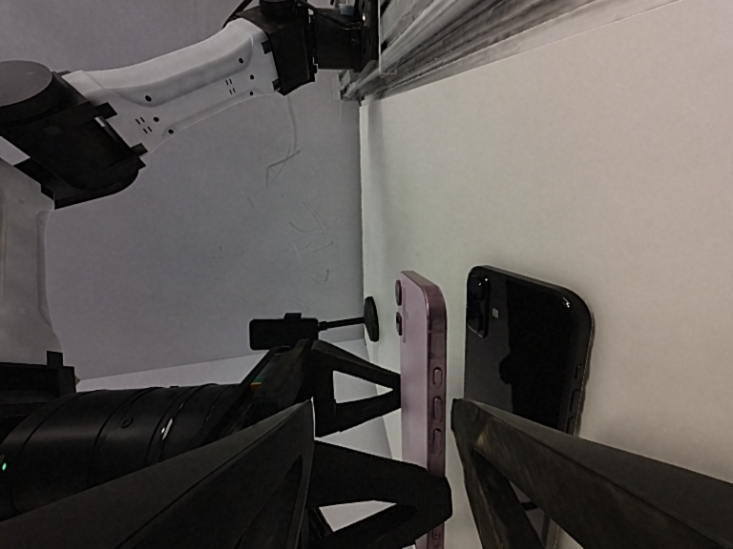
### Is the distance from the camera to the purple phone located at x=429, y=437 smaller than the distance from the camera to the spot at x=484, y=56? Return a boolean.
True

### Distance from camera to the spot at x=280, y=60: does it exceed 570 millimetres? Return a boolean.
False

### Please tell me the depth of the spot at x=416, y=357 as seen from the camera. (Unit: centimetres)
Around 11.0 centimetres.

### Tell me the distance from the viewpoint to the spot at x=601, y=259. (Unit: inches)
About 3.3 inches from the camera.

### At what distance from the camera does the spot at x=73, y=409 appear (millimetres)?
I'd estimate 124 millimetres.

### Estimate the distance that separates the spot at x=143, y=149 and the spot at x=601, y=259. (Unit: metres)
About 0.382 metres, straight-line.

